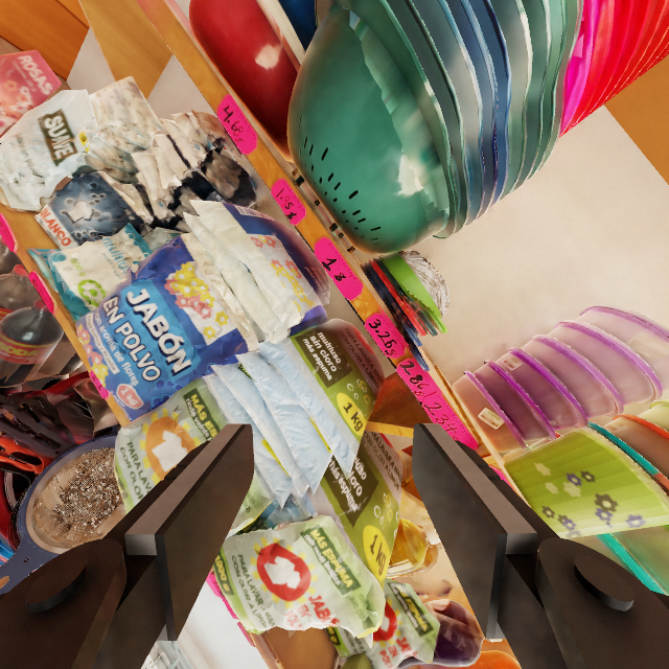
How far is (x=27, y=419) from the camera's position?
300 millimetres

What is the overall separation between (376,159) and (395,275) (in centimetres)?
14.0

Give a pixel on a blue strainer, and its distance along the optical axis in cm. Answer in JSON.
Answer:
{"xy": [38, 544], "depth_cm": 25.5}

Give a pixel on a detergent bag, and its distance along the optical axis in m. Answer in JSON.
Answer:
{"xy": [260, 582], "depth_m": 0.248}

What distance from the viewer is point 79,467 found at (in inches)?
13.46

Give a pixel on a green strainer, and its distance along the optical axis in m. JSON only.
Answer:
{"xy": [394, 264], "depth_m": 0.297}

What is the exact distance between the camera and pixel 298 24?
24.2 centimetres

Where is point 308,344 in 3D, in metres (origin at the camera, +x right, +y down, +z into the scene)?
(-0.032, 0.012, 0.269)

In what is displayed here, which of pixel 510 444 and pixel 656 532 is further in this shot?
pixel 510 444

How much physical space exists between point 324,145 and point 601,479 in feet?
1.205

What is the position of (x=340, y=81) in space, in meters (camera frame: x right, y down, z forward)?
(0.004, -0.187, 0.160)

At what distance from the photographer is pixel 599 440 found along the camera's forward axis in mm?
198

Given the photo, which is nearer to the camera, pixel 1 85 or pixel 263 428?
pixel 263 428

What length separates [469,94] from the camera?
5.19 inches

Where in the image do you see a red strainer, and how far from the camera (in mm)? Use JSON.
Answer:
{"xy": [393, 293], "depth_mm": 281}

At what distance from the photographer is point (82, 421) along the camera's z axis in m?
0.400

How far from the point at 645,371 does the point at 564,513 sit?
0.197 metres

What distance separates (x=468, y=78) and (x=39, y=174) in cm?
58.6

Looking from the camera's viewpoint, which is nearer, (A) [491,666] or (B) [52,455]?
(B) [52,455]

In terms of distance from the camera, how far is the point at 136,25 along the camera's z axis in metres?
0.453

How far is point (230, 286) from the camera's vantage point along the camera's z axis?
10.95 inches
